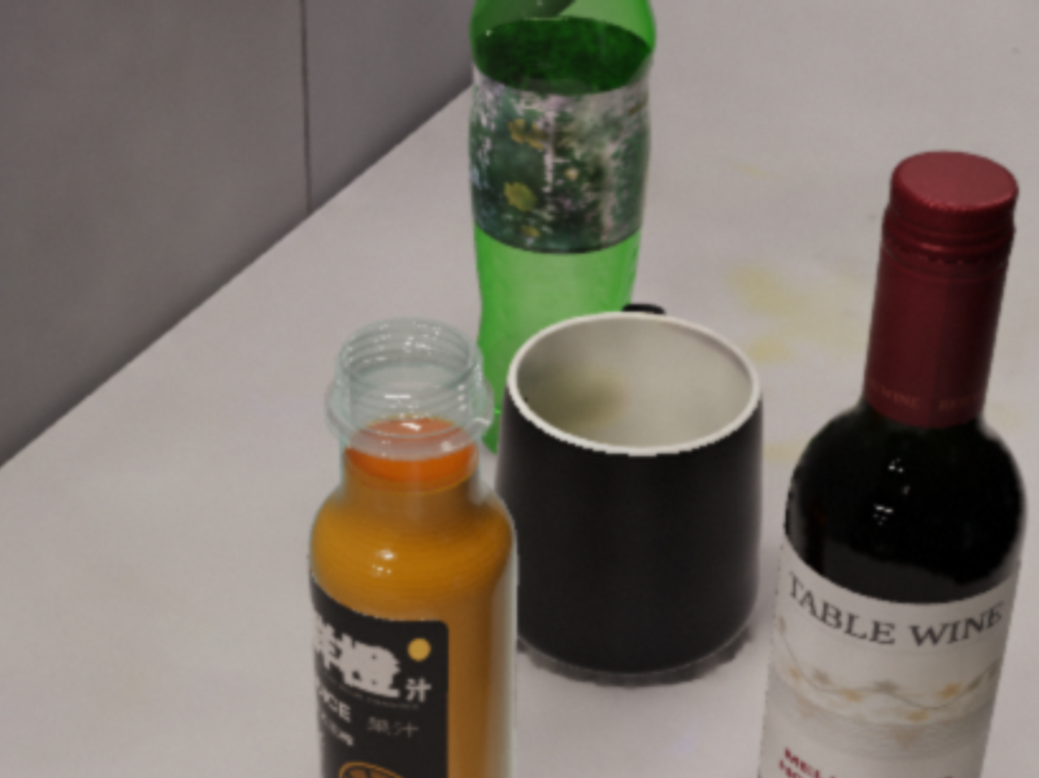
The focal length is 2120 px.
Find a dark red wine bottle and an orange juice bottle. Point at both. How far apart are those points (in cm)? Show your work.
Dark red wine bottle: pixel (913, 715), depth: about 54.1 cm
Orange juice bottle: pixel (406, 477), depth: about 51.2 cm
Gap in the image plane: about 14.0 cm
Depth gap = 54.1 - 51.2 = 2.9 cm
Distance = sqrt(gap in the image plane^2 + depth gap^2) = sqrt(14.0^2 + 2.9^2) = 14.3 cm
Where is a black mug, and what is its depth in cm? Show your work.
Position in the image: (579, 482)
Edges: (628, 304), (628, 676)
Size in the image = 676 - 304 = 372 px
Real size: about 12.4 cm
Depth = focal length * real size / size in the image = 2120 * 12.4 / 372 = 70.7 cm
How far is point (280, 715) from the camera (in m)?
0.679
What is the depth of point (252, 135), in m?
0.879
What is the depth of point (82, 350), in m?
0.813
